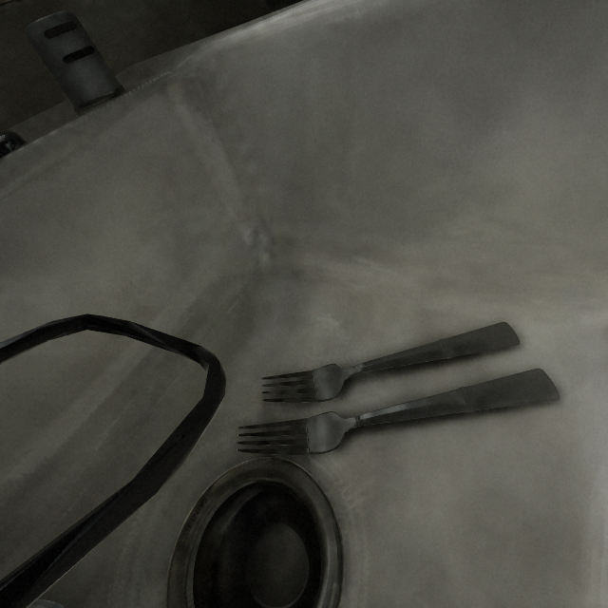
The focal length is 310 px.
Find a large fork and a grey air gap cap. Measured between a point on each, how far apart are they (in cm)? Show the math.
Large fork: at (329, 438), depth: about 21.7 cm
Grey air gap cap: at (76, 61), depth: about 24.1 cm
Offset across the image: about 33.8 cm
Depth offset = 24.1 - 21.7 = 2.4 cm
Straight-line distance = sqrt(offset across the image^2 + depth offset^2) = sqrt(33.8^2 + 2.4^2) = 33.9 cm
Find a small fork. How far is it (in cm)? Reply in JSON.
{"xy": [489, 340], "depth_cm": 22.0}
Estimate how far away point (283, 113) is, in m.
0.262
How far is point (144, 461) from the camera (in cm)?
24.9
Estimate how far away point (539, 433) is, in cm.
18.0
